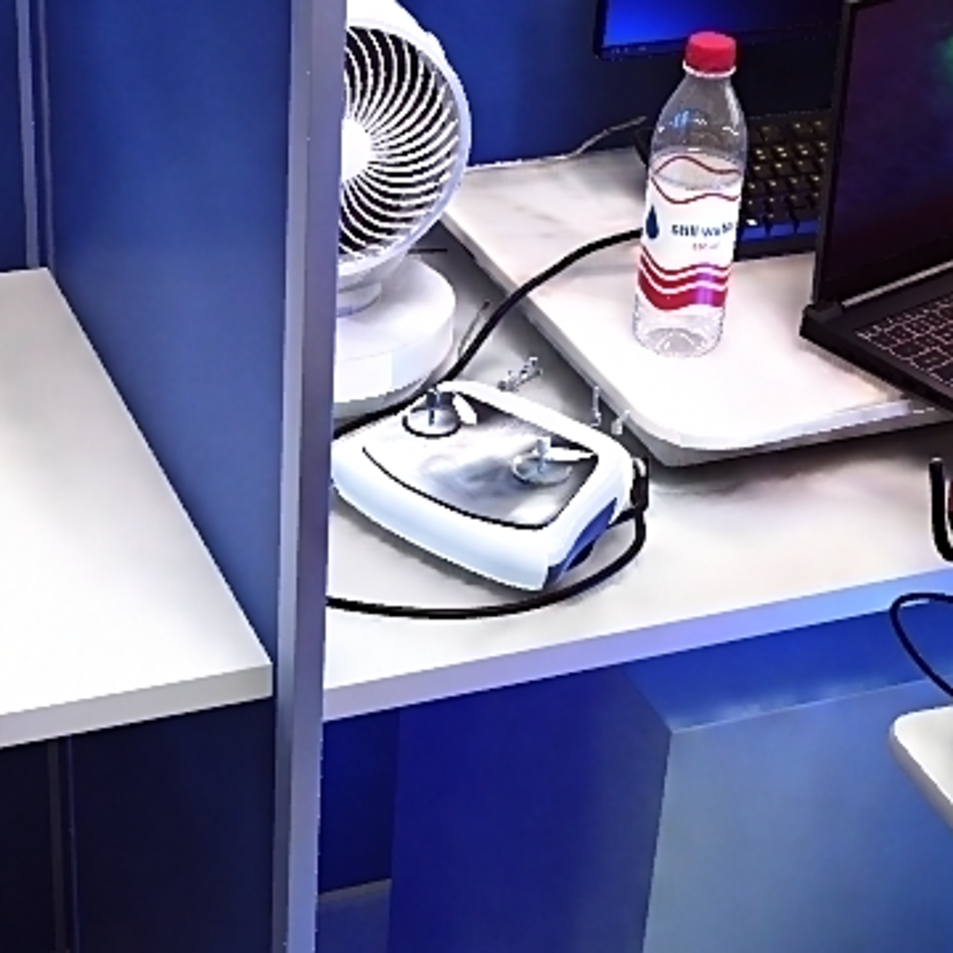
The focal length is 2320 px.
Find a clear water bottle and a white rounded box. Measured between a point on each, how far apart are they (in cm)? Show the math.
Clear water bottle: at (684, 154), depth ≈ 155.7 cm
White rounded box: at (475, 504), depth ≈ 147.5 cm
Gap in the image plane ≈ 27.5 cm
Depth gap = 155.7 - 147.5 = 8.2 cm
Straight-line distance = √(gap in the image plane² + depth gap²) = √(27.5² + 8.2²) = 28.7 cm
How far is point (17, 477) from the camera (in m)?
1.586
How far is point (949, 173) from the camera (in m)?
1.671
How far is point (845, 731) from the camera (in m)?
1.615
